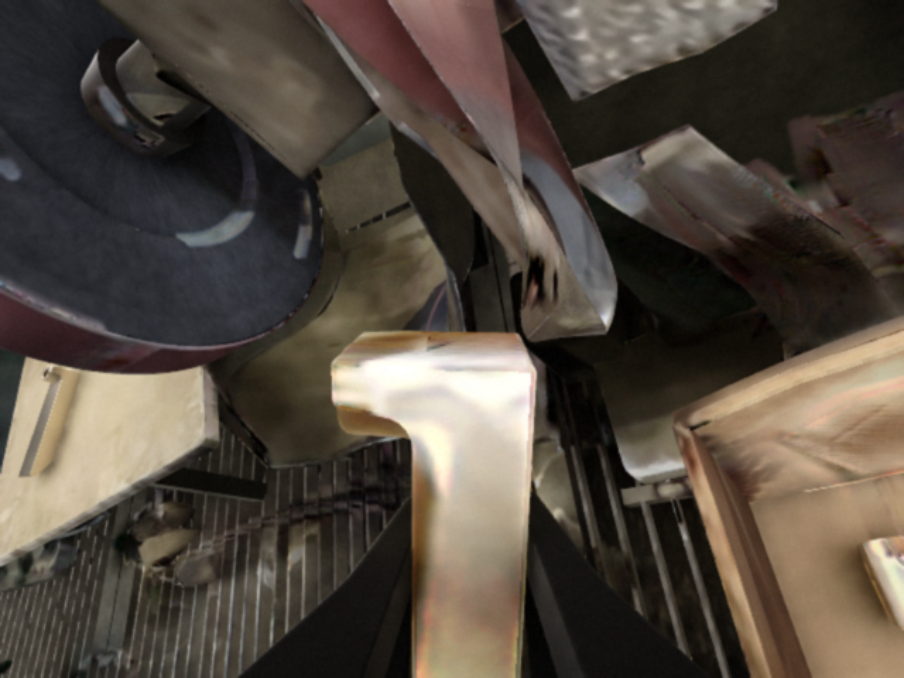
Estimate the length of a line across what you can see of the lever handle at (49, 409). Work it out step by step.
Real span ≈ 12.4 cm
Opposite edges: (27, 477), (63, 368)
Span in pixels = √((63 - 27)² + (477 - 368)²) = 115 px
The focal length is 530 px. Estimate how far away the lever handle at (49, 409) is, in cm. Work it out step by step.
Depth = focal length · real span / span in pixels = 530 · 12.4 / 115 = 57.1 cm
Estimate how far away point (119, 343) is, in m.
0.28
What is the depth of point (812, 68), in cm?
32.4
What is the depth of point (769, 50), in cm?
31.0
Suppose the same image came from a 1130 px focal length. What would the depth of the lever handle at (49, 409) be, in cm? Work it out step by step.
Depth = focal length · real span / span in pixels = 1130 · 12.4 / 115 = 121.8 cm
